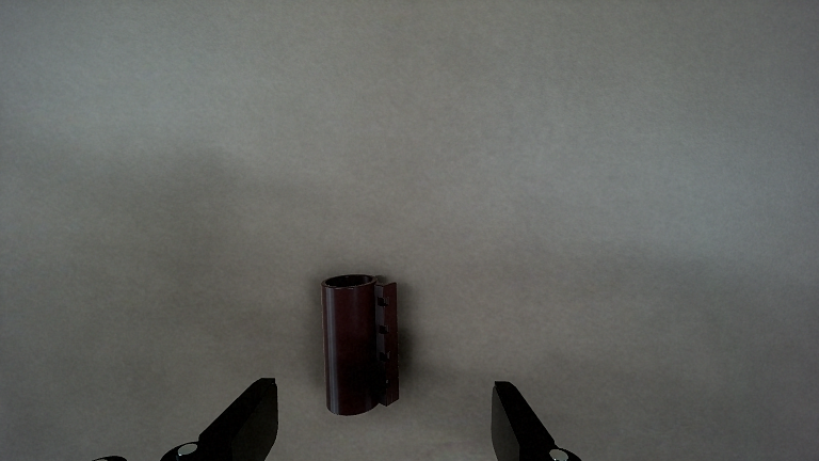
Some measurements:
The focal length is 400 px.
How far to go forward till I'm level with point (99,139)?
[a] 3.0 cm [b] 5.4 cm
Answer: [b] 5.4 cm
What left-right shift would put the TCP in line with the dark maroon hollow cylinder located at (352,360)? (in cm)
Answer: 1.7 cm to the left
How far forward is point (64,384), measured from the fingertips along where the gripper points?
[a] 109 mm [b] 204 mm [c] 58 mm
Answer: [c] 58 mm
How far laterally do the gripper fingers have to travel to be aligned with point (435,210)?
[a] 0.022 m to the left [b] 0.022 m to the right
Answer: [b] 0.022 m to the right
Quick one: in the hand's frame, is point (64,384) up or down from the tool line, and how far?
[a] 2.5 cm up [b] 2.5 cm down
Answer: [b] 2.5 cm down
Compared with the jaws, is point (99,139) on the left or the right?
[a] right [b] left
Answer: [b] left
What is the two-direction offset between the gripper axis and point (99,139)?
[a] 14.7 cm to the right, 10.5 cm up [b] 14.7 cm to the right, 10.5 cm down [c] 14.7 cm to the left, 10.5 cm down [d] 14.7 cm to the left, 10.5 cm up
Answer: [d] 14.7 cm to the left, 10.5 cm up
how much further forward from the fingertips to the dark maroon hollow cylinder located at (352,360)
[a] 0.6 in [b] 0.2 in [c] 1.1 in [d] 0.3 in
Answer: [c] 1.1 in
